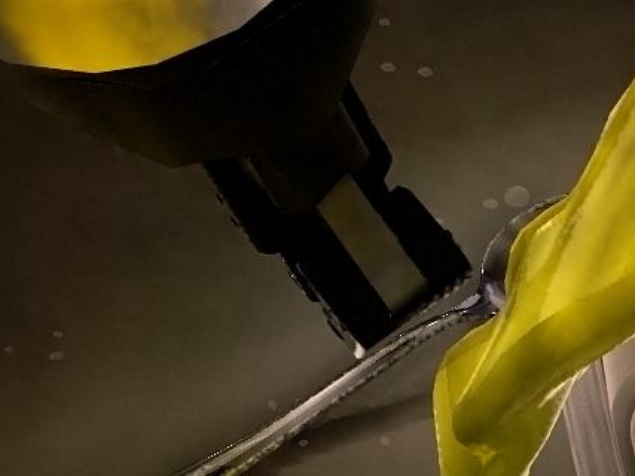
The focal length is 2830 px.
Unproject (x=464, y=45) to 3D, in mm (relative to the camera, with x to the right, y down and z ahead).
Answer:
(41, -54, 789)

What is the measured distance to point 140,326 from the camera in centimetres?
75.0

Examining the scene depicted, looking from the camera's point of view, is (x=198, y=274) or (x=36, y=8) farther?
(x=198, y=274)

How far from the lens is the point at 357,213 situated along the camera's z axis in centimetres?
54.7

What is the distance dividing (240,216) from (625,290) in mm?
282

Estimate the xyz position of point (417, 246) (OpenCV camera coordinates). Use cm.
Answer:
(1.9, 0.2, 54.6)

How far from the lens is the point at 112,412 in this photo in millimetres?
739

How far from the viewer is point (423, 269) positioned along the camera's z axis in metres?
0.546

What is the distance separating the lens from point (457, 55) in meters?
0.787

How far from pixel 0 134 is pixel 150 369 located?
3.19 inches

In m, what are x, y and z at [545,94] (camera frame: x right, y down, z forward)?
(0.063, -0.040, 0.783)

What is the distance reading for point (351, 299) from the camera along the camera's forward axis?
54.5 centimetres

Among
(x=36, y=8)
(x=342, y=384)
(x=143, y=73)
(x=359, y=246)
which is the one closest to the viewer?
(x=36, y=8)

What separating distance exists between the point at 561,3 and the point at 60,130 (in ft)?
0.476

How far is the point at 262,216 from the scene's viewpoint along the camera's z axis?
58.1 centimetres

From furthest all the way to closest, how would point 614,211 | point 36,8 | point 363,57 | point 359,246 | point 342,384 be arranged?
point 363,57, point 342,384, point 359,246, point 36,8, point 614,211

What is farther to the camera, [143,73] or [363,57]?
[363,57]

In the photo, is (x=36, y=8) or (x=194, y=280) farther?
(x=194, y=280)

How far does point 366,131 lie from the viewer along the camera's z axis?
0.580 meters

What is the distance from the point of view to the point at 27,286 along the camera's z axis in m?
0.754

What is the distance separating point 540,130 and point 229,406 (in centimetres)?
11.8

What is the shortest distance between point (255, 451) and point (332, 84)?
217mm

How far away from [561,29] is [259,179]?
26.4cm
